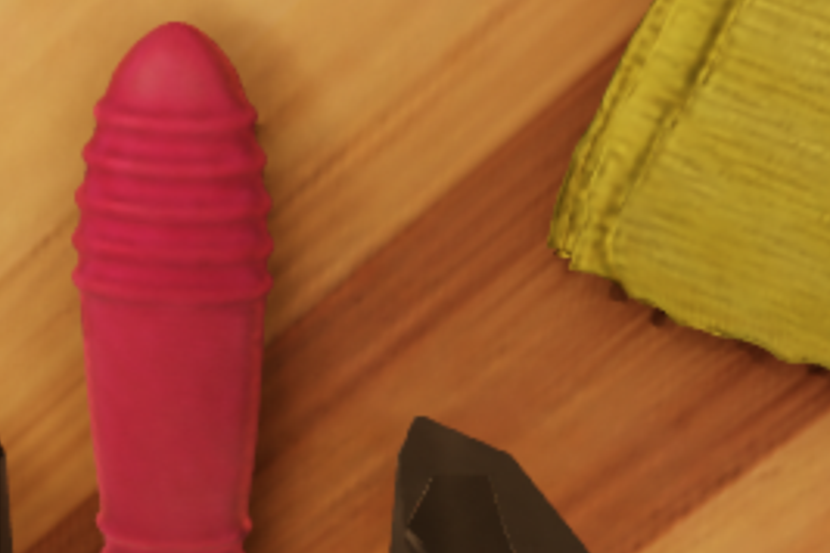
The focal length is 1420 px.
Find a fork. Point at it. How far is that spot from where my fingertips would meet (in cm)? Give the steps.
Where the fingertips would meet: at (196, 526), depth ≈ 14.8 cm
Fork: at (160, 374), depth ≈ 17.0 cm
Ahead = object depth − fingertip depth = 17.0 − 14.8 = 2.2 cm
Right of the fingertips ≈ -0.6 cm
Down from the fingertips ≈ -1.3 cm
Distance = √(ahead² + right² + down²) = √(2.2² + (-0.6)² + (-1.3)²) = 2.6 cm
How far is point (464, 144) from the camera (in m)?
0.18
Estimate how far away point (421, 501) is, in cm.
12.6
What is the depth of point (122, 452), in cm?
17.6
